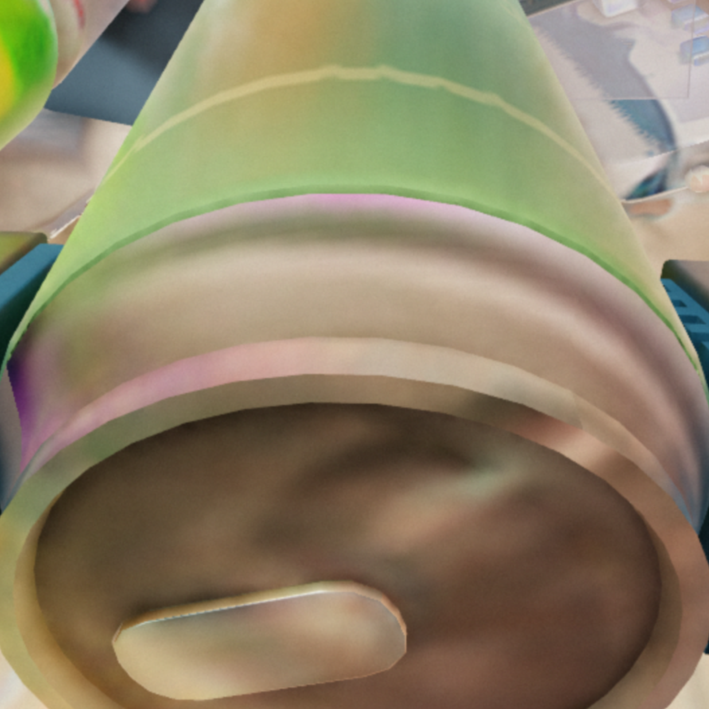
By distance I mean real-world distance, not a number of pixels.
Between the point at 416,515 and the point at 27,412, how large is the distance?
0.081 ft

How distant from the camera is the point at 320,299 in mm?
44

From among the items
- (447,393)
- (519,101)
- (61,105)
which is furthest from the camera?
(61,105)

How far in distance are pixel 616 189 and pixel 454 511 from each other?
0.284 meters

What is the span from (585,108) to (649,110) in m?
0.029

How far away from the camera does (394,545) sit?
50 mm

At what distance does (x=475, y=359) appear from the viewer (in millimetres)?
42

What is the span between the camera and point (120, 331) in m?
0.047

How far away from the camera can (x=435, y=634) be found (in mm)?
56

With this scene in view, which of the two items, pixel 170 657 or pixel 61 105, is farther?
pixel 61 105

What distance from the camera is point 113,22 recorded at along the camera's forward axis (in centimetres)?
20.4

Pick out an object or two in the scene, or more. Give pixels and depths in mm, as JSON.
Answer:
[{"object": "green can", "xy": [424, 493], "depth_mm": 48}]

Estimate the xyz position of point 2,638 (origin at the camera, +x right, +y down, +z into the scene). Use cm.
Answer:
(-2.3, 1.9, 5.4)

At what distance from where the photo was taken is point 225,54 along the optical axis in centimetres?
7.2

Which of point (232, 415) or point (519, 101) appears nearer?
point (232, 415)

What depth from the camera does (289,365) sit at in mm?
41

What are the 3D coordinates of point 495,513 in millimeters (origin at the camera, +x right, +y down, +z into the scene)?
(8, 9, 48)
